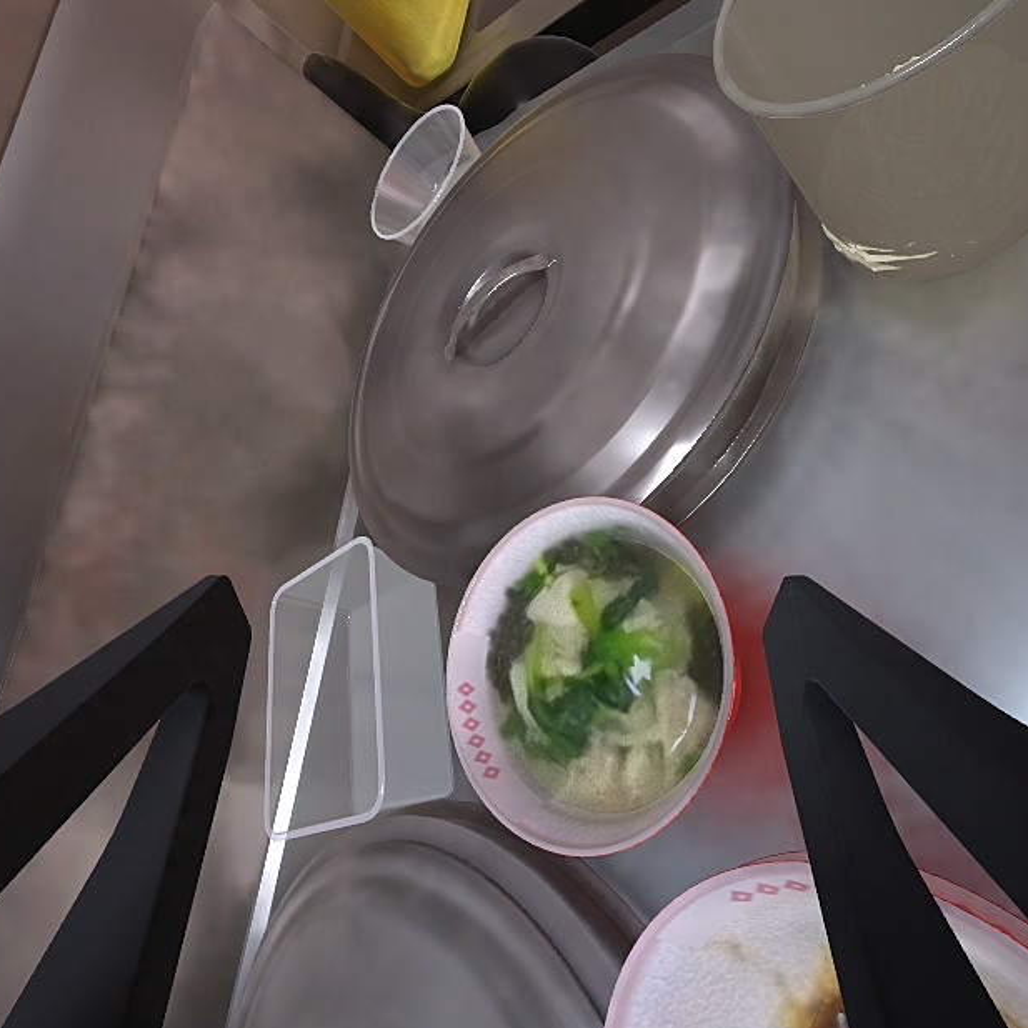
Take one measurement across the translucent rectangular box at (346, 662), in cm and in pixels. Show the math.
Actual span ≈ 21.7 cm
Edges: (336, 549), (361, 822)
Apparent span = √((361 - 336)² + (822 - 549)²) = 274 px
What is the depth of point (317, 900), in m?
0.480
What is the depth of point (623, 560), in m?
0.348
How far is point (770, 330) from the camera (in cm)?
37.7
